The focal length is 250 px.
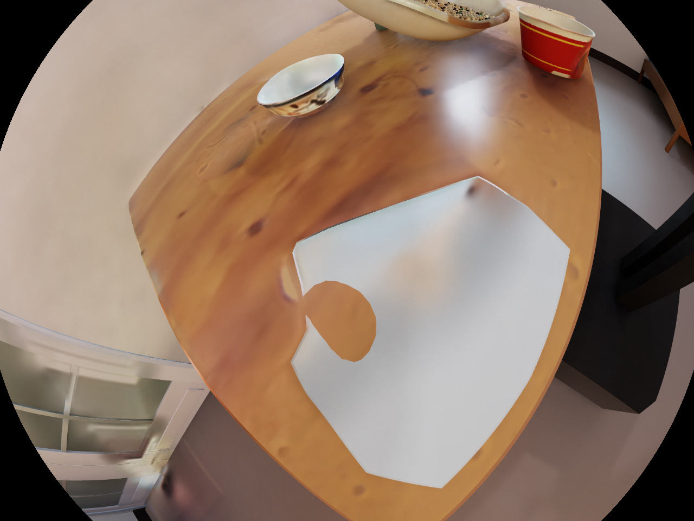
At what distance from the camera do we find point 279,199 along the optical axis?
0.703ft

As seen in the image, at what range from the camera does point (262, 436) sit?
0.447ft

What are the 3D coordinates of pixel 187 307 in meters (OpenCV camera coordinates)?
(-0.151, 0.044, 0.202)

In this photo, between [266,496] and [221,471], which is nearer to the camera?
[266,496]

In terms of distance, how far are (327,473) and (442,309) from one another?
125 mm

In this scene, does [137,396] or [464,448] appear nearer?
[464,448]

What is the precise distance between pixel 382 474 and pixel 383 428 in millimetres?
31

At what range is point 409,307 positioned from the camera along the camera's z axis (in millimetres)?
143

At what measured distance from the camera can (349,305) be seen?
0.156m

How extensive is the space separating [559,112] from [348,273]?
0.274 m

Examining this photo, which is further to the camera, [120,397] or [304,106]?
[120,397]

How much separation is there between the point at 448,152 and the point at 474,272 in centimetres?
10.4

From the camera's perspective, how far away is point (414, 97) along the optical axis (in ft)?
0.725

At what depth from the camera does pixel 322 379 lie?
0.140m

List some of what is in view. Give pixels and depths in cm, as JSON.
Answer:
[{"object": "round tapered container", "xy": [535, 52], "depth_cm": 17.8}, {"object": "flat white sheet", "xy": [446, 347], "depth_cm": 12.7}, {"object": "small white bowl", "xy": [315, 77], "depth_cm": 27.2}]

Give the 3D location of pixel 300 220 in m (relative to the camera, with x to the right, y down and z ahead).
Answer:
(-0.038, -0.032, 0.197)

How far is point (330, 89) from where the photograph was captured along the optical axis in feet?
0.729

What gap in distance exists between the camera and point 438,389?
119 millimetres
